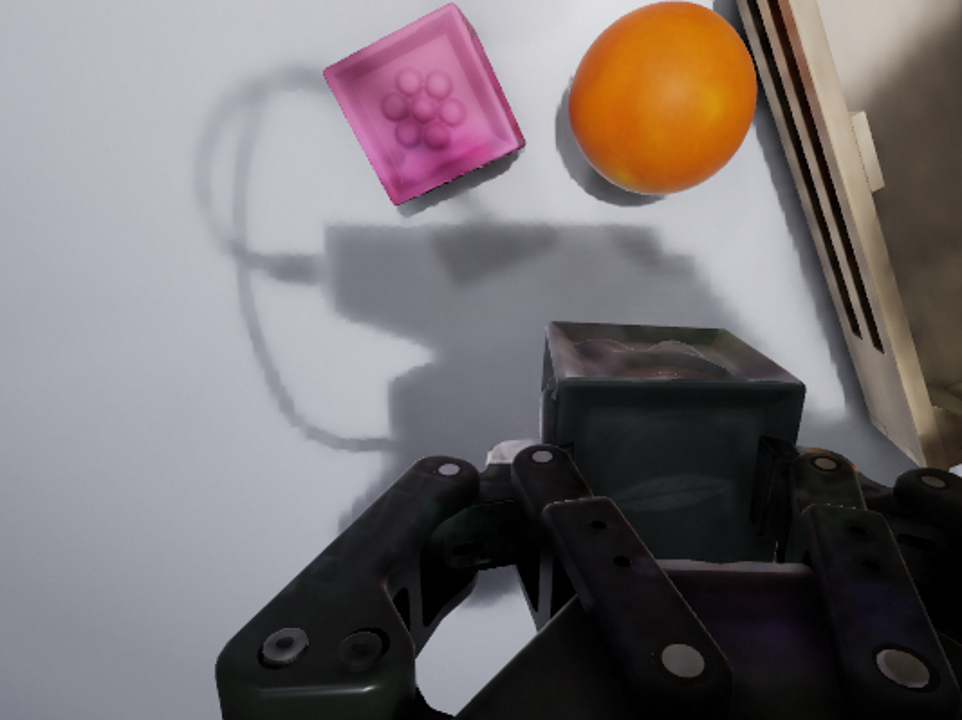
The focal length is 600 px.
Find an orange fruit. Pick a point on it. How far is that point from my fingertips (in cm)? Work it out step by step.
Where the fingertips would meet: at (643, 419), depth ≈ 17.0 cm
Orange fruit: at (665, 73), depth ≈ 20.4 cm
Forward = object depth - fingertip depth = 20.4 - 17.0 = 3.4 cm
Right of the fingertips ≈ 1.3 cm
Down from the fingertips ≈ -11.4 cm
Total distance = √(forward² + right² + down²) = √(3.4² + 1.3² + (-11.4)²) = 12.0 cm
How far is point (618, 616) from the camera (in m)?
0.08
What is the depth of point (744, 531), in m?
0.15
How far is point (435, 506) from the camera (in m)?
0.11
